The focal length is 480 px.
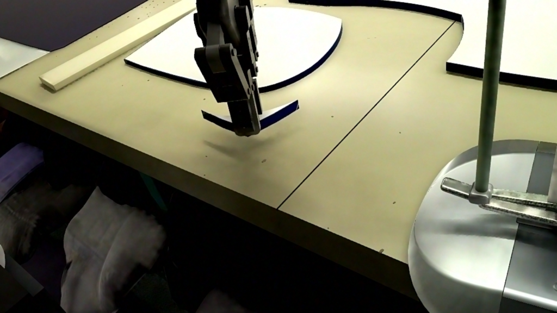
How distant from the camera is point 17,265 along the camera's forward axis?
1.246 ft

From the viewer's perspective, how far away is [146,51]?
63.7 cm

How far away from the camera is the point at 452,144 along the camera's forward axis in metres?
0.373

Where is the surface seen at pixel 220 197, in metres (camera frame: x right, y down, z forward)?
(-0.050, 0.036, 0.413)

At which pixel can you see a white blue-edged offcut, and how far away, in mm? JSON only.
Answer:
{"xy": [276, 113], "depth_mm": 418}

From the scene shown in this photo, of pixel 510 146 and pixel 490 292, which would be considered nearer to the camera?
pixel 490 292

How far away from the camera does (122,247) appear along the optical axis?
79.9 cm

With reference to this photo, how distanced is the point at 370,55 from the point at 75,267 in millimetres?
645

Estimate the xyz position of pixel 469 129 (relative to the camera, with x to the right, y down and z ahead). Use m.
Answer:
(0.153, -0.022, 0.382)

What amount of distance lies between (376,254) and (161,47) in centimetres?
44.5

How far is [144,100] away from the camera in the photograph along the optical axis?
0.545 metres

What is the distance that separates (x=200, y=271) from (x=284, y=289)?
146 millimetres

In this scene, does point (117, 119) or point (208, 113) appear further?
point (117, 119)

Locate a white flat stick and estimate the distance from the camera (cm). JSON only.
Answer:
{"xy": [141, 29], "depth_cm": 69.7}

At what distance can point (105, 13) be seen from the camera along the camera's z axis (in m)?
0.819

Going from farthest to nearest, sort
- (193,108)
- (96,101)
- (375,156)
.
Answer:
(96,101), (193,108), (375,156)

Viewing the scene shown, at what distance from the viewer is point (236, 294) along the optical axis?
94.2cm

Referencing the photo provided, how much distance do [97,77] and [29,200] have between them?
56.6 centimetres

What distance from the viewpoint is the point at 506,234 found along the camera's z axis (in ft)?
0.922
